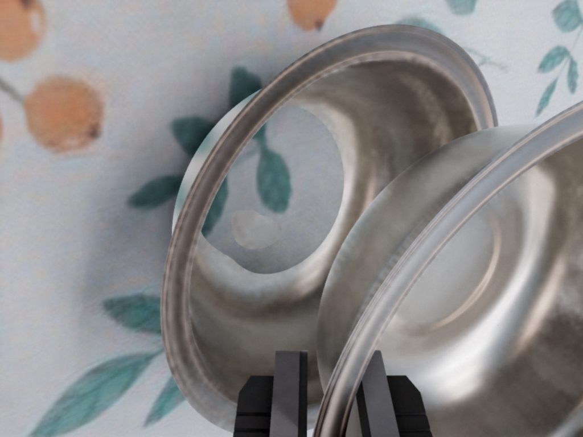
From where this photo was taken, how far away is the point at <491, 85> (millimeters)?
Answer:
about 283 mm
From where this photo was taken, how far away is the point at <180, 99> (millimeters)?
Answer:
about 189 mm
From where this photo was taken, how far away is the point at <172, 435> (millimeters)?
Answer:
about 246 mm
From where this photo was taken, how far away is the point at <390, 331> (millimeters)?
Answer:
about 181 mm
From where this photo was taken, how far away is the point at <530, 60> (millimeters)?
Answer:
about 294 mm
From where this photo was taken, how far away is the point at <378, 378> (millimeters)?
Answer:
about 128 mm
